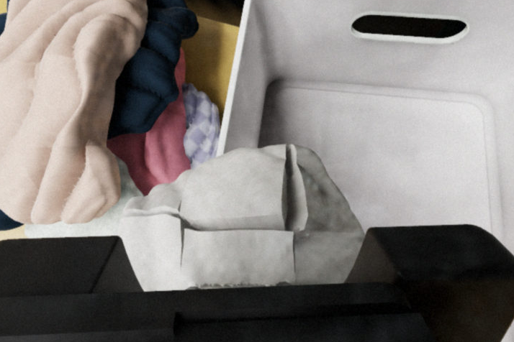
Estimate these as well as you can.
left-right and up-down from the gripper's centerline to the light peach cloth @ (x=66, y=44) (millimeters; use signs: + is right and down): (-130, -77)
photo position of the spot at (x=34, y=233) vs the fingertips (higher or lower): higher
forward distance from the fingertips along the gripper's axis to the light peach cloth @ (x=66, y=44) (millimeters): 178
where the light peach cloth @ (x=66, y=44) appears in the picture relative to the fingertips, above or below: above
